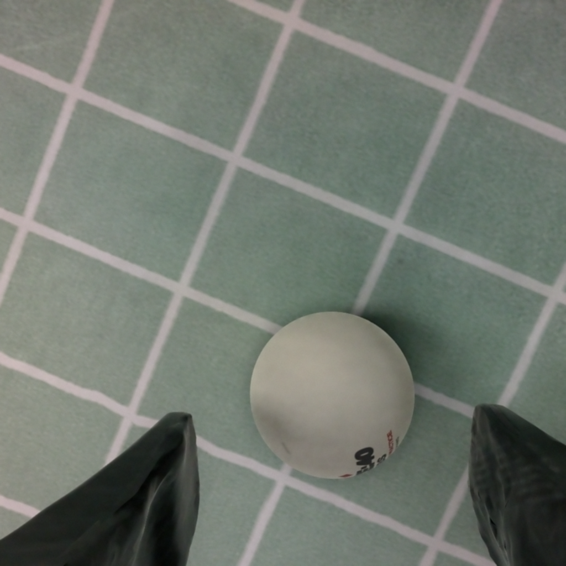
[request] Estimate how far from the lens the surface at (x=228, y=122) is.
[reply] 157 mm
[request] What's the along-axis gap between the gripper tips and the surface at (x=27, y=401)?
[reply] 42 mm
[request] Is the surface at (x=554, y=256) sitting left or right of the fingertips?
[reply] Right
[request] Please tell me if, in the camera image, the end effector must shift up or down to be aimed at the surface at (x=228, y=122).
[reply] Up
